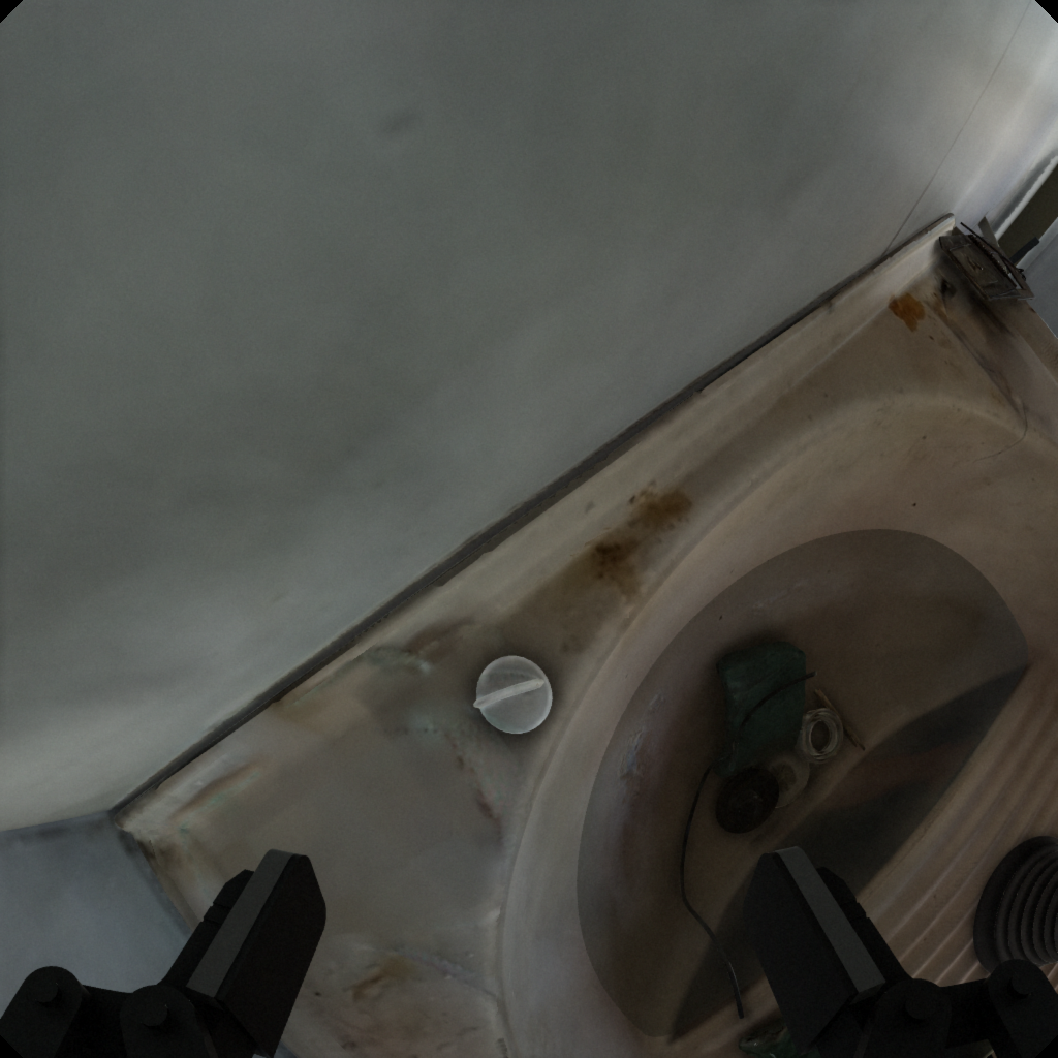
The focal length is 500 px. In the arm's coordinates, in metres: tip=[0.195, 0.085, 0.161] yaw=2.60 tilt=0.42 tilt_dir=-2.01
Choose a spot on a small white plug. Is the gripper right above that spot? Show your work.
Small white plug: at (517, 697)
Going straight down, the gripper lands at: (544, 779)
Offset right in the image ~ -0.008 m
Offset up in the image ~ 0.035 m
Image right, in the arm's axes = (cos(yaw), sin(yaw)) = (cos(2.60), sin(2.60)) = (-0.857, 0.516)
Image up, in the arm's axes = (-sin(yaw), cos(yaw)) = (-0.516, -0.857)
Move = offset right * image right + offset up * image up = -0.008 * (-0.857, 0.516) + 0.035 * (-0.516, -0.857) = (-0.011, -0.034) m
Goal = tip + move = (0.195, 0.085) + (-0.011, -0.034) = (0.184, 0.051) m
Distance to move = sqrt((-0.011)**2 + (-0.034)**2) = 0.036 m
Lined up (within 0.02 m)? 0.036 >= 0.02, so no
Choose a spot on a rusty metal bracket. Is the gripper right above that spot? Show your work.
Rusty metal bracket: at (998, 288)
Going straight down, the gripper lands at: (544, 779)
Offset right in the image ~ 0.298 m
Offset up in the image ~ 0.247 m
Image right, in the arm's axes = (cos(yaw), sin(yaw)) = (cos(2.60), sin(2.60)) = (-0.857, 0.516)
Image up, in the arm's axes = (-sin(yaw), cos(yaw)) = (-0.516, -0.857)
Move = offset right * image right + offset up * image up = 0.298 * (-0.857, 0.516) + 0.247 * (-0.516, -0.857) = (-0.383, -0.058) m
Goal = tip + move = (0.195, 0.085) + (-0.383, -0.058) = (-0.188, 0.027) m
Distance to move = sqrt((-0.383)**2 + (-0.058)**2) = 0.387 m
Lined up (within 0.02 m)? 0.387 >= 0.02, so no
